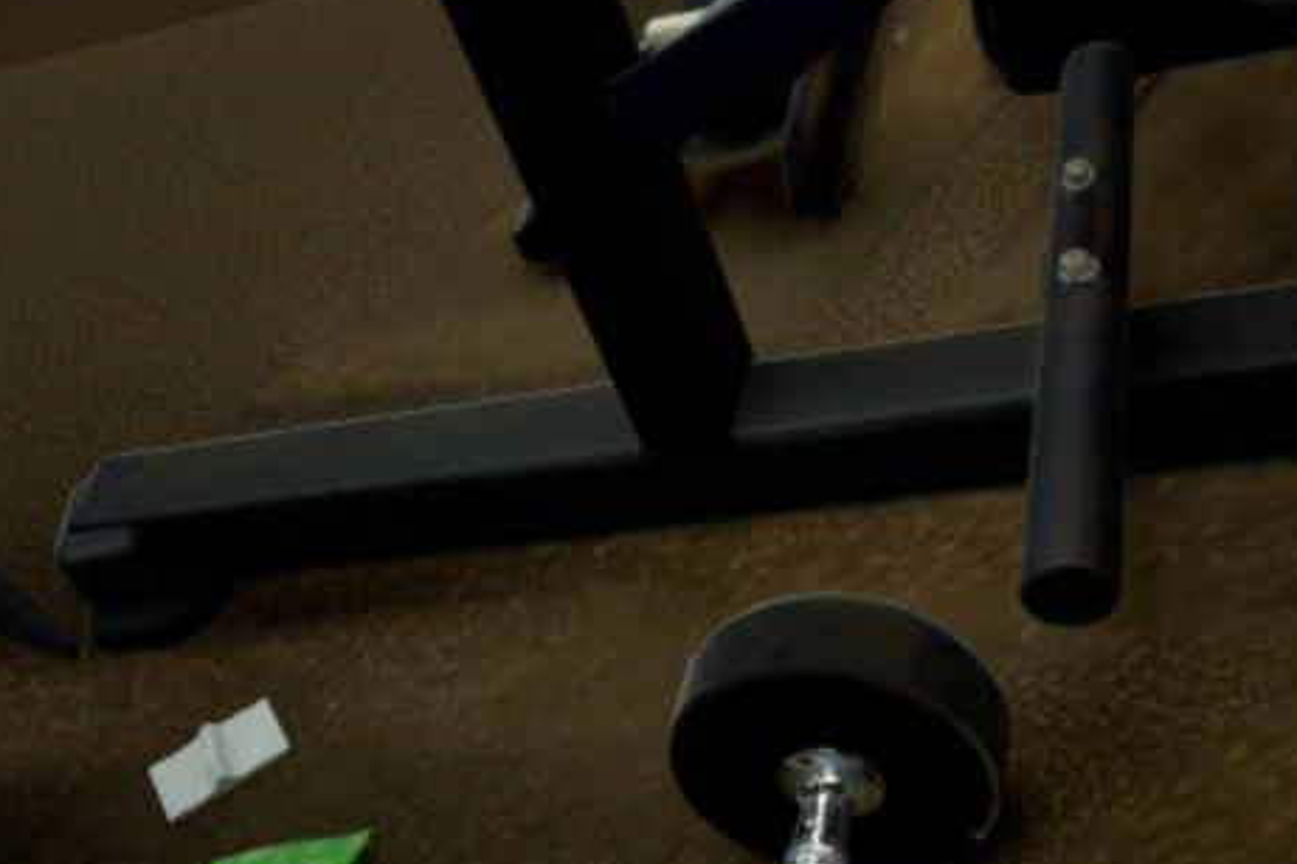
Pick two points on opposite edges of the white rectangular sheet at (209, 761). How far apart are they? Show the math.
True size ≈ 7.7 cm
Endpoints: (158, 794), (276, 720)
Size in pixels = √((276 - 158)² + (794 - 720)²) = 139 px
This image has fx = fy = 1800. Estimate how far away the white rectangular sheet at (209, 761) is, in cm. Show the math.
Distance = focal length × true size / size in pixels = 1800 × 7.7 / 139 = 99.7 cm
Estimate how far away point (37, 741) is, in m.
1.100
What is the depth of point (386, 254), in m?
1.404
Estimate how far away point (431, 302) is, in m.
1.336
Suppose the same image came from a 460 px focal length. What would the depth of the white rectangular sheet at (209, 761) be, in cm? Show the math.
Distance = focal length × true size / size in pixels = 460 × 7.7 / 139 = 25.5 cm
